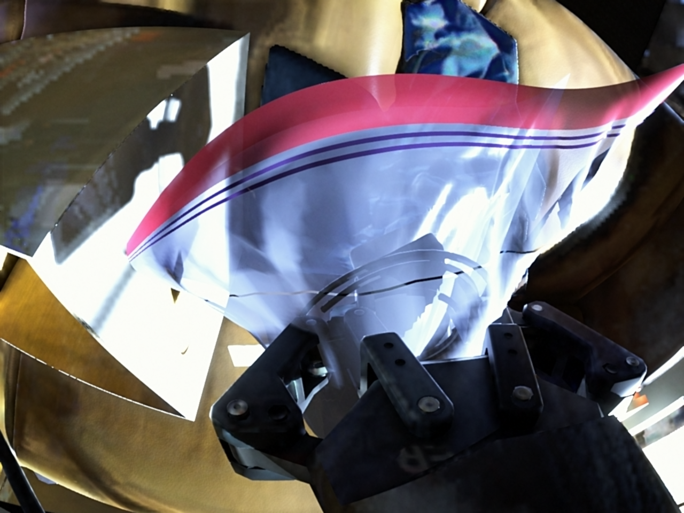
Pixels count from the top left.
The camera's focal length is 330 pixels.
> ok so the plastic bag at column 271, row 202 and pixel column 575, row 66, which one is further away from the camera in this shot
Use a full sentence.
Of the pair the plastic bag at column 271, row 202 and pixel column 575, row 66, the one farther out is pixel column 575, row 66.
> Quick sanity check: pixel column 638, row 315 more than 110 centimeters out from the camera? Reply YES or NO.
NO
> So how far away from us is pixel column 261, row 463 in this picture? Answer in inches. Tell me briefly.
Pixel column 261, row 463 sits 2.9 inches from the camera.
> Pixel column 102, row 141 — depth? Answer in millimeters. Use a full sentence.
In this image, the depth of pixel column 102, row 141 is roughly 116 millimeters.
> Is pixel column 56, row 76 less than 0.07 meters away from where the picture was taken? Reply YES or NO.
NO
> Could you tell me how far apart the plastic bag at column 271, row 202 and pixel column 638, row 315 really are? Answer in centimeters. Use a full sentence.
distance from the plastic bag at column 271, row 202 to pixel column 638, row 315 is roughly 78.4 centimeters
